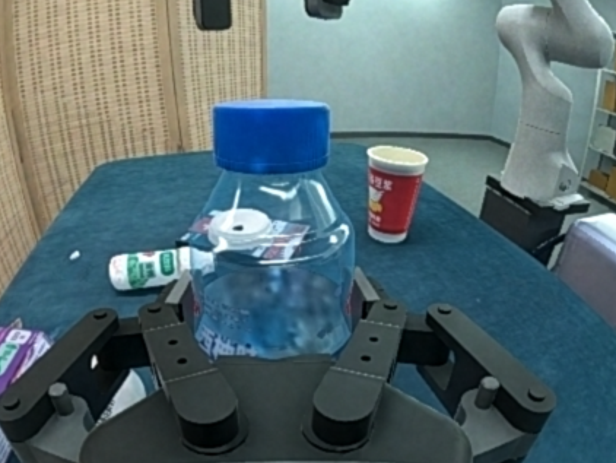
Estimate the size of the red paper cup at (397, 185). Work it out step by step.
Physical span ~ 13.0 cm
Edges: (397, 147), (397, 242)
Apparent span = 242 - 147 = 95 px
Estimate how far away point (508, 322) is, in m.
0.297
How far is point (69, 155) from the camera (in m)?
0.909
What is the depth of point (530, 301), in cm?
32.1
